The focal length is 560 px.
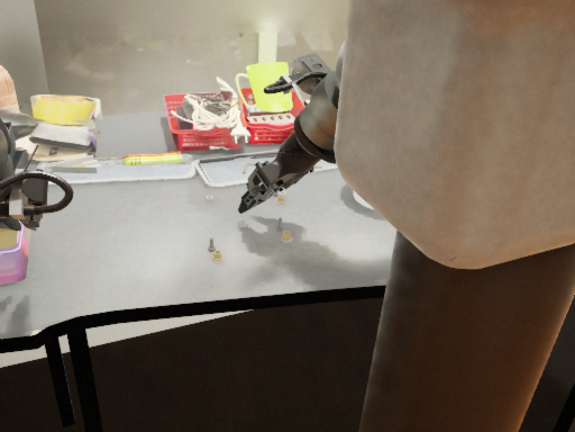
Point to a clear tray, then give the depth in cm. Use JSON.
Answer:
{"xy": [171, 172], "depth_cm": 93.5}

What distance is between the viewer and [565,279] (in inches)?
13.89

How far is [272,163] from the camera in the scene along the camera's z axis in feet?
2.325

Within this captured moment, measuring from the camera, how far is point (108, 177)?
90.9 cm

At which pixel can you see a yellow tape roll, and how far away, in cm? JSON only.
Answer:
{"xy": [48, 111], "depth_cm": 100.2}

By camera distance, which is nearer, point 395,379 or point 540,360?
point 540,360

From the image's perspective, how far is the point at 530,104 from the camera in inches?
9.83

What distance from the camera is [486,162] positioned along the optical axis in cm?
26.6

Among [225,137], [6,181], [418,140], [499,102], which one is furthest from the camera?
[225,137]

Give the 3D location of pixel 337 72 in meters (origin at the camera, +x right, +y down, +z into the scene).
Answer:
(0.052, -0.150, 0.590)

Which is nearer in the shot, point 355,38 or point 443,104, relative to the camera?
point 443,104

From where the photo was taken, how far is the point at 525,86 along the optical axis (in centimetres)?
24.6

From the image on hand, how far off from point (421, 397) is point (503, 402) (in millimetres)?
57

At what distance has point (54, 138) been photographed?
3.135ft

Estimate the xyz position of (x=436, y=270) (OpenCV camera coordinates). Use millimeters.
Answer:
(97, 36, 367)

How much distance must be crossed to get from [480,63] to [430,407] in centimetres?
27.0

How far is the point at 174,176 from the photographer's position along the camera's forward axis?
925 mm

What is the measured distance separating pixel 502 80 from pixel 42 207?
31.5 centimetres

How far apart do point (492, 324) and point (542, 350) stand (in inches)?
2.19
